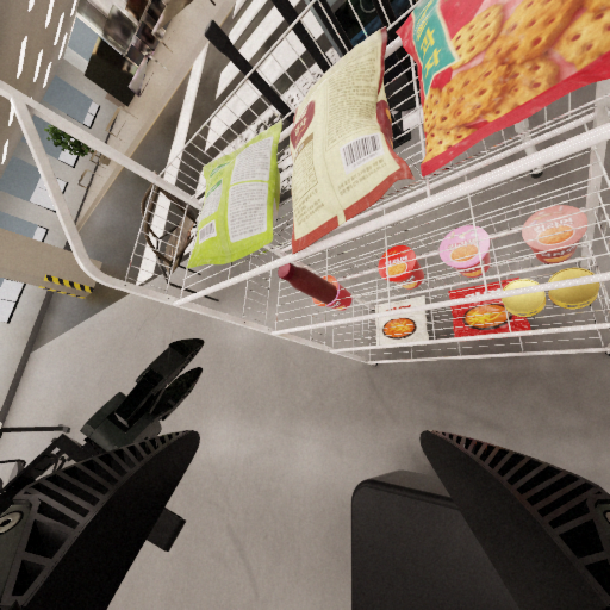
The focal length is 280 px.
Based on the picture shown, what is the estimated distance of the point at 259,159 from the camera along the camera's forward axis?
15.49 inches

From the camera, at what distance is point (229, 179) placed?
40.0 centimetres

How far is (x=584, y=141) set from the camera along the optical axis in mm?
182

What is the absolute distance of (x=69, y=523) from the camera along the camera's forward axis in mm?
69

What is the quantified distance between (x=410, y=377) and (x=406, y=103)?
1372mm

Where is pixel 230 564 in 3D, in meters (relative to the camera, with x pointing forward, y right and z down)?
(1.367, -0.366, 1.275)

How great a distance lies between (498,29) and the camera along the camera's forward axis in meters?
0.199

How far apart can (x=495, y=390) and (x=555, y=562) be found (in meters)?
0.999

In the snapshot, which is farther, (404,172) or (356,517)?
(356,517)

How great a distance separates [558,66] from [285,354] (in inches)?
56.82

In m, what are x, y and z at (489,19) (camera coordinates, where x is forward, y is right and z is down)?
(0.204, 0.135, -0.209)

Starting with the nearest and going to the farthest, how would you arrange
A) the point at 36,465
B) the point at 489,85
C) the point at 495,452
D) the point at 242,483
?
the point at 495,452
the point at 489,85
the point at 36,465
the point at 242,483

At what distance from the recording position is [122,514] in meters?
0.078

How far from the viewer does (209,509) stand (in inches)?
62.19

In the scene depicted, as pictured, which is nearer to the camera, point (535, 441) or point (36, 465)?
point (36, 465)

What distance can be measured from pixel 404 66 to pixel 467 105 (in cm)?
156.5

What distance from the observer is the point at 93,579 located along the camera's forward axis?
0.068m
